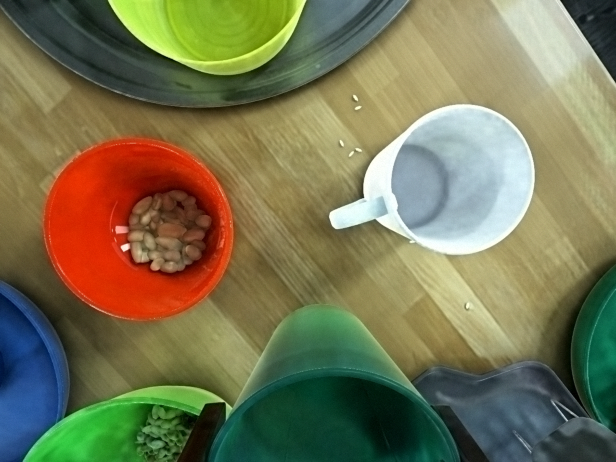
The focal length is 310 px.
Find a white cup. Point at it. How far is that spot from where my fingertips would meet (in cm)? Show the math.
Where the fingertips would meet: pixel (326, 412), depth ≈ 12.2 cm
White cup: pixel (433, 198), depth ≈ 23.4 cm
Forward = object depth - fingertip depth = 23.4 - 12.2 = 11.2 cm
Right of the fingertips ≈ 8.7 cm
Down from the fingertips ≈ -9.5 cm
Total distance = sqrt(forward^2 + right^2 + down^2) = sqrt(11.2^2 + 8.7^2 + (-9.5)^2) = 17.1 cm
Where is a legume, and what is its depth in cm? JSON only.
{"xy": [172, 242], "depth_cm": 22.7}
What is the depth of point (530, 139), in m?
0.233
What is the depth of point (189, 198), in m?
0.226
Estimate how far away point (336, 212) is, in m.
0.170
